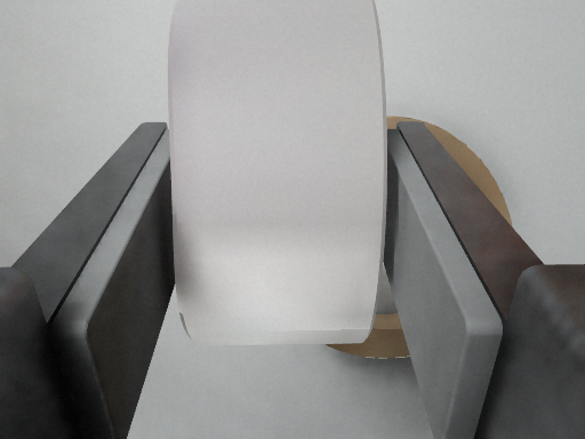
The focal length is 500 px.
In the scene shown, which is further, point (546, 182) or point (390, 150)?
point (546, 182)

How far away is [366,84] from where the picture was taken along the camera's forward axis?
66 millimetres

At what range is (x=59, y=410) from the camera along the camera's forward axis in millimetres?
44

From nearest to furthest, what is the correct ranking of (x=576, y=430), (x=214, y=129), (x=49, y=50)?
1. (x=576, y=430)
2. (x=214, y=129)
3. (x=49, y=50)

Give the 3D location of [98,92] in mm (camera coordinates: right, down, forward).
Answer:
(-91, -60, 237)

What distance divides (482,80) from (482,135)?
2.3 centimetres

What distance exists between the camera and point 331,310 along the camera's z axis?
7.4 cm

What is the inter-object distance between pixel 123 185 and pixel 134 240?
11 millimetres

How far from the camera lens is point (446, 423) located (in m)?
0.048

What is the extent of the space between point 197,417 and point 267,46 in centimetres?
22.2

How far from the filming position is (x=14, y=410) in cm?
3.6

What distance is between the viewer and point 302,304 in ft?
0.240

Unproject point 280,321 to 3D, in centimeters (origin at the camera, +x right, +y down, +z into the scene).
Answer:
(-0.2, 1.5, 7.6)

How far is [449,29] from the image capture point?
0.217 metres

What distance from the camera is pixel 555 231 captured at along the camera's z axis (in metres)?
0.221

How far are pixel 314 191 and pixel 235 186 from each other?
0.40 inches

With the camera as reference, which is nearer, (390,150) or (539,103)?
(390,150)
